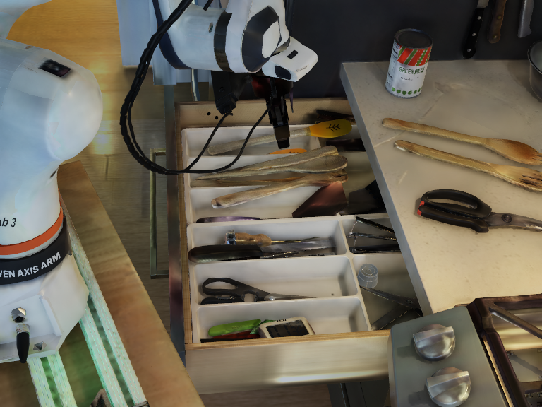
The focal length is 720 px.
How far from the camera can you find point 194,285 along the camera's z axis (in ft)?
3.863

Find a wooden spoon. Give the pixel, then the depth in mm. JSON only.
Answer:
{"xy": [319, 162], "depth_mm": 1410}

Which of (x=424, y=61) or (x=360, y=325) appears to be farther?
(x=424, y=61)

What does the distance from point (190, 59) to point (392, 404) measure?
1.925 ft

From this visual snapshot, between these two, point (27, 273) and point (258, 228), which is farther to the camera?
point (258, 228)

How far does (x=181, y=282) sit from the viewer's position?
109.3 centimetres

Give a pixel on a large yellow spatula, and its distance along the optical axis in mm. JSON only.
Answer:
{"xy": [331, 128], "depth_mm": 1487}

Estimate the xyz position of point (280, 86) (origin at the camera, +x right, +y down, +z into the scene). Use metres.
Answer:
(0.016, -0.200, 1.231)

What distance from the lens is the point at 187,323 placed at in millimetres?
1070

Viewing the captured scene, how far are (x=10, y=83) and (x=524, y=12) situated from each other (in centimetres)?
112.4

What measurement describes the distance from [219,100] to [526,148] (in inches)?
22.38

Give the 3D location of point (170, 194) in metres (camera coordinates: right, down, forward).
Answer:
(-0.173, -0.015, 1.235)

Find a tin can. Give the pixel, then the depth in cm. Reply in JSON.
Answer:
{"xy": [407, 78], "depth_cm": 138.3}

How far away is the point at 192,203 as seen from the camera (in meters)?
1.362

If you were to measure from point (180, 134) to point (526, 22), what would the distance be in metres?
0.740

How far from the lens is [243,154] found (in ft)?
4.927

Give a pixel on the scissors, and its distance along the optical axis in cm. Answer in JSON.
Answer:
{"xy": [477, 220], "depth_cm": 114.4}

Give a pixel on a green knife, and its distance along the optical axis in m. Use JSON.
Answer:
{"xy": [245, 323], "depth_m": 1.167}

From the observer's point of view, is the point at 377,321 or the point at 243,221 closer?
the point at 377,321

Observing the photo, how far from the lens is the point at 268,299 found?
121.2 centimetres

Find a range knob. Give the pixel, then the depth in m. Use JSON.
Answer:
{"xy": [431, 347], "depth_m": 0.945}

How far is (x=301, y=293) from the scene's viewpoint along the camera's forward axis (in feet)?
4.048

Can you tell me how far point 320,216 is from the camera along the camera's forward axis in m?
1.313
